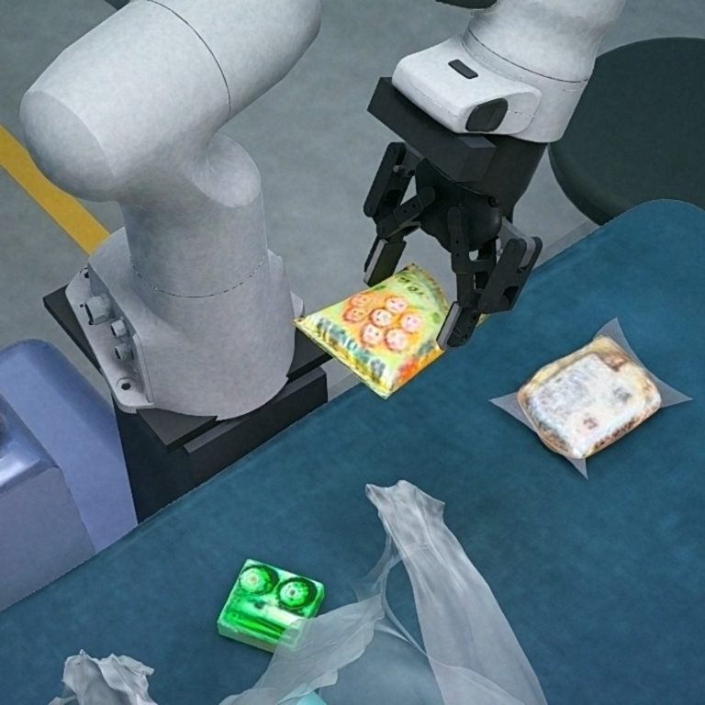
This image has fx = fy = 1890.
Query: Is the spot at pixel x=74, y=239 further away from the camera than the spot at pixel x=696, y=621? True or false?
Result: true
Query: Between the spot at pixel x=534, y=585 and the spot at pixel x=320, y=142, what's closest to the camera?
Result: the spot at pixel x=534, y=585
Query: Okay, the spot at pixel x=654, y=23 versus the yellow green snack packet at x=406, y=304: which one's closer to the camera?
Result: the yellow green snack packet at x=406, y=304
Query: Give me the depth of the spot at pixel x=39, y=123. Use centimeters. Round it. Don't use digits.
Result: one hundred twenty-nine centimetres
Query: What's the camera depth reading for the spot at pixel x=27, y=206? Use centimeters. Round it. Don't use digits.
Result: two hundred seventy-nine centimetres
